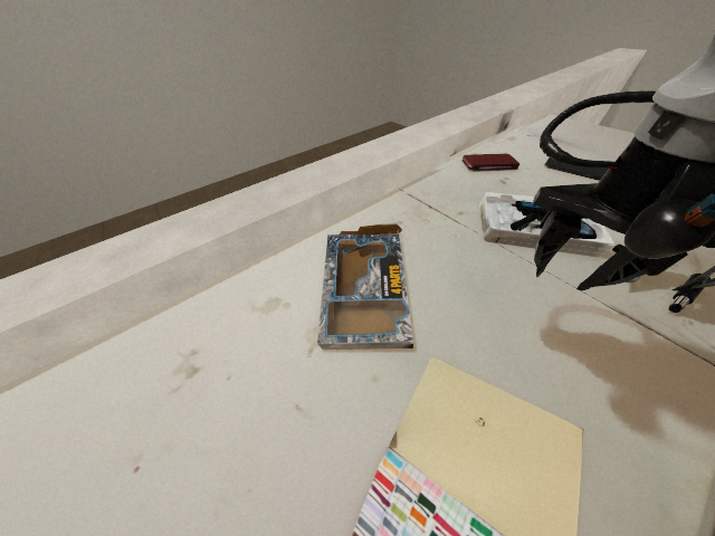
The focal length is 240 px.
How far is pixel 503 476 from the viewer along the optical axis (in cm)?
28.4

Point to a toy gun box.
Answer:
(359, 308)

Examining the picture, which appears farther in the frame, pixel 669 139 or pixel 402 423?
pixel 402 423

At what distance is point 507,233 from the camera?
1.688ft

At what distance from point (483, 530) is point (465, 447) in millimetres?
72

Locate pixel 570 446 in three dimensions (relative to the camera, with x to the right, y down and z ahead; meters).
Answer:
(0.267, 0.224, 0.300)

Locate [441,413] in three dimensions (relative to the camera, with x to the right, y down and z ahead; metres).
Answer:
(0.116, 0.200, 0.328)

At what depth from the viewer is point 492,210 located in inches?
23.46

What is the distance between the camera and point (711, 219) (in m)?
0.149

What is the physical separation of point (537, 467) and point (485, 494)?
0.074m

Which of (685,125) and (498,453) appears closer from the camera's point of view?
(685,125)

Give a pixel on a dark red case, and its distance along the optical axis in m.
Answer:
[509,164], 0.734 m

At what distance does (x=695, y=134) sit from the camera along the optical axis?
15.8 centimetres

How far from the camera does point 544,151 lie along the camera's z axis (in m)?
0.234

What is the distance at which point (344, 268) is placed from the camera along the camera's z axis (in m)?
0.510

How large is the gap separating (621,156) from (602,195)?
0.032m

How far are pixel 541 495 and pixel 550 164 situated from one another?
84.4 centimetres

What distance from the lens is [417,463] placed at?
0.295 meters
